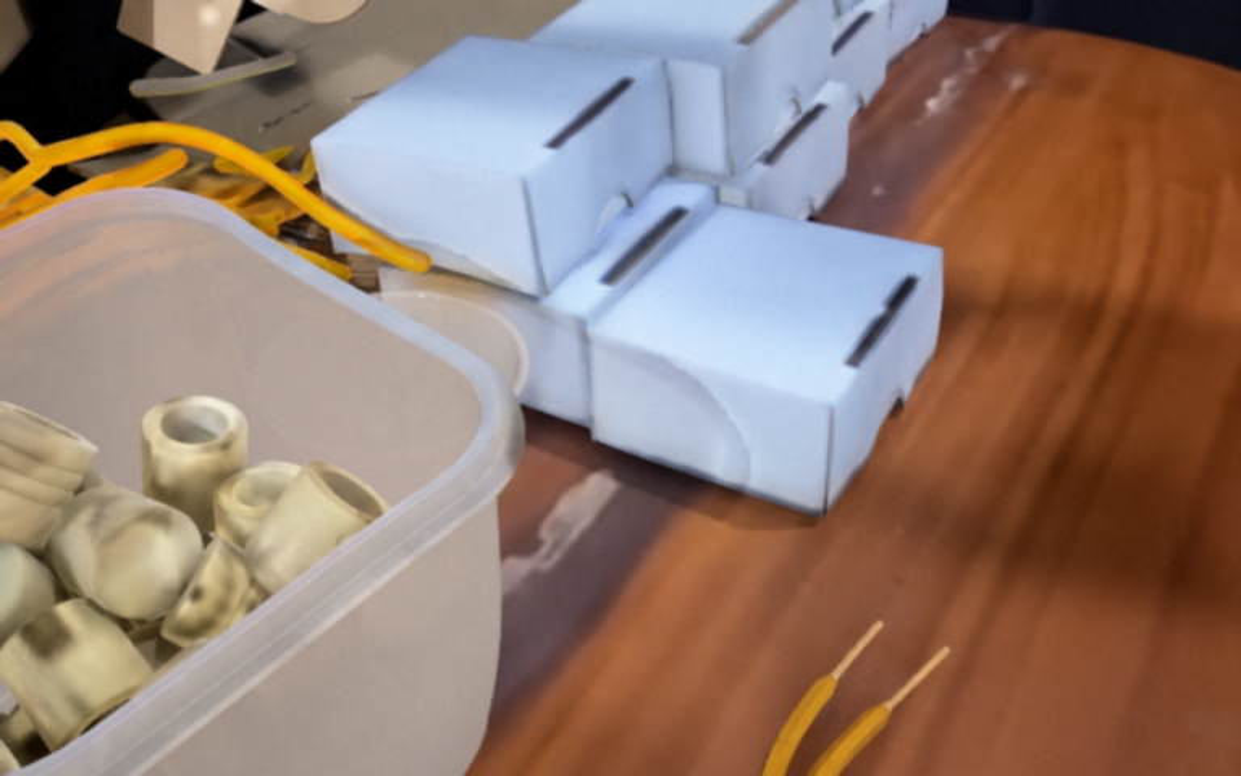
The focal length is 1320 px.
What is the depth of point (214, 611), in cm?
23.7
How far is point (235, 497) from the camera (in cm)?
26.2
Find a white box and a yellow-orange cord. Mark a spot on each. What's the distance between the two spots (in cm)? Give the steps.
White box: pixel (731, 317), depth ≈ 31.7 cm
Yellow-orange cord: pixel (823, 684), depth ≈ 26.5 cm
Offset across the image ≈ 7.8 cm
Depth offset = 31.7 - 26.5 = 5.2 cm
Distance = sqrt(offset across the image^2 + depth offset^2) = sqrt(7.8^2 + 5.2^2) = 9.4 cm
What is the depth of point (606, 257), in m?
0.335
